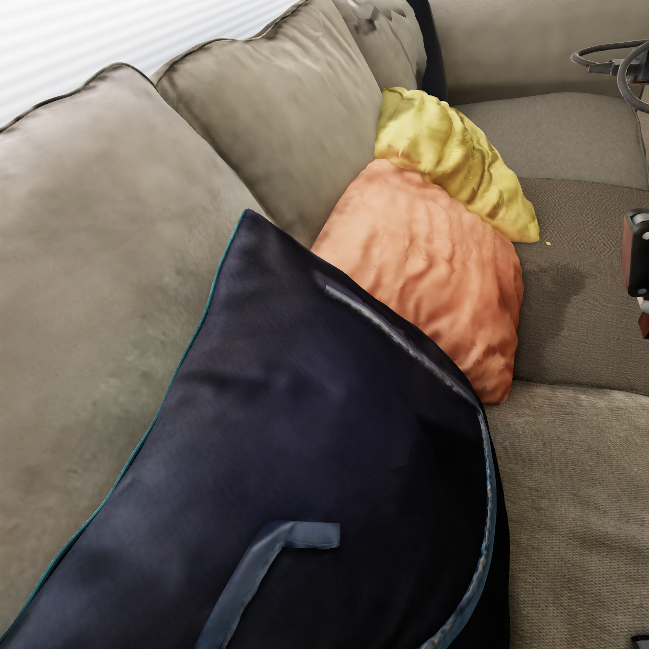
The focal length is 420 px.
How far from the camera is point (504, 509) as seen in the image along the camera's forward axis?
41.2 centimetres

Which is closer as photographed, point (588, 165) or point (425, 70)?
point (588, 165)

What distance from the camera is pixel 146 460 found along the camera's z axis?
266 millimetres

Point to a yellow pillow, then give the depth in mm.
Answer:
(476,176), 796 mm

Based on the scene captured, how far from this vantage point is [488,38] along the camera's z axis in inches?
51.19

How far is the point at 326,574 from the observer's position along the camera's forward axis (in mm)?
258

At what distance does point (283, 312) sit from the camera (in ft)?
1.119

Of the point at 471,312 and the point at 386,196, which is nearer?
the point at 471,312

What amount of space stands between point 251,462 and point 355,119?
70.0cm

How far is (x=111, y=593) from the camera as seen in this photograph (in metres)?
0.219

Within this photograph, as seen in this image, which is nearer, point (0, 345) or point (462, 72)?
point (0, 345)

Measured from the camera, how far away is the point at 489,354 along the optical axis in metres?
0.603

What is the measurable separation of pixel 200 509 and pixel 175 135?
0.418m

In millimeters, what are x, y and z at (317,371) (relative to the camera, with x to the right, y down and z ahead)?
(-5, 36, 319)

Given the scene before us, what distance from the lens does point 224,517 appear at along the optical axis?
24.8 centimetres

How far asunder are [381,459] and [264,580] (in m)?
0.111

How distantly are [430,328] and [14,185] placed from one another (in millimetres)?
479

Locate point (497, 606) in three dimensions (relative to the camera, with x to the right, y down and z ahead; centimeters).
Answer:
(14.7, 24.0, 36.0)
